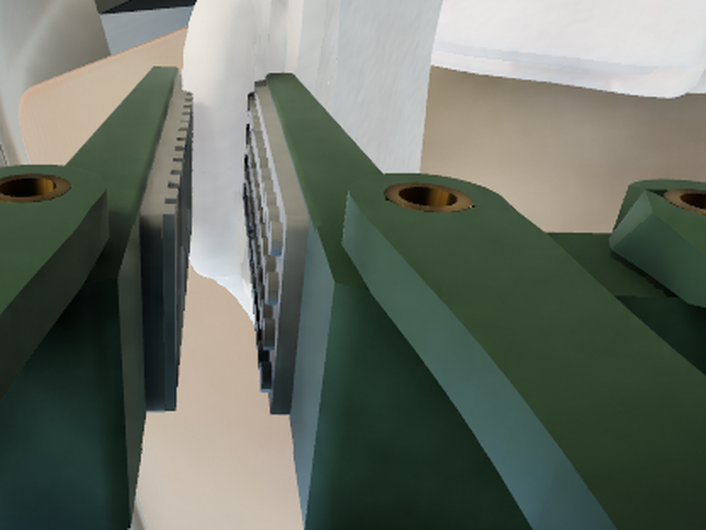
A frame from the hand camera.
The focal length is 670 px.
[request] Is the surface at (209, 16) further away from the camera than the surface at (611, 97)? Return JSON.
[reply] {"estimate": false}
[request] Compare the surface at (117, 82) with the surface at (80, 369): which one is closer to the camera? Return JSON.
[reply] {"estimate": "surface at (80, 369)"}
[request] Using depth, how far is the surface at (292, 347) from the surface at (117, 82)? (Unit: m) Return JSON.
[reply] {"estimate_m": 0.567}
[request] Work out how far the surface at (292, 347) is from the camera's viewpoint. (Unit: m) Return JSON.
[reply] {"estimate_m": 0.064}
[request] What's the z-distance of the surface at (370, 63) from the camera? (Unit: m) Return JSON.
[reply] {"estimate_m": 0.215}
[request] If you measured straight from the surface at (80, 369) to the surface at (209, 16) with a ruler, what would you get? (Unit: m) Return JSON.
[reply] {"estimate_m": 0.072}
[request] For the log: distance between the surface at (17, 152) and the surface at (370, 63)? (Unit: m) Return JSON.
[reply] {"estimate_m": 0.578}
